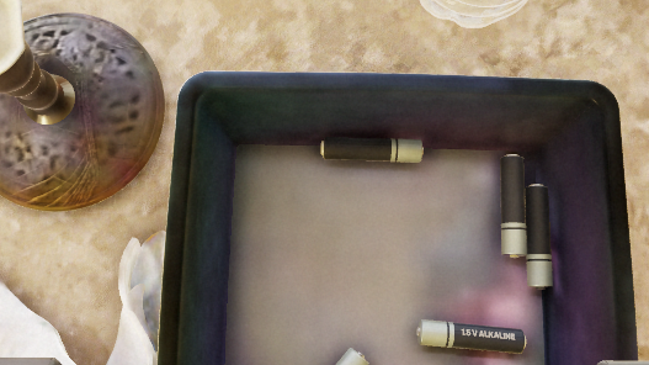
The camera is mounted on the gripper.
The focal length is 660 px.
How far from the camera would you say the dark candlestick at (84, 77) is?
=> 289 mm
How much farther into the scene does the surface at (126, 183) lie than the surface at (54, 350)?
=> 40 mm
What's the z-distance of the battery at (535, 271) from the camera?
=> 279 mm
How far would I have to move to get from the battery at (535, 271) to the surface at (54, 350) in a straight line?
=> 196 mm
the depth at the surface at (592, 99)?
=> 256 mm
What's the range from the camera to the surface at (362, 269)?
=> 286 mm
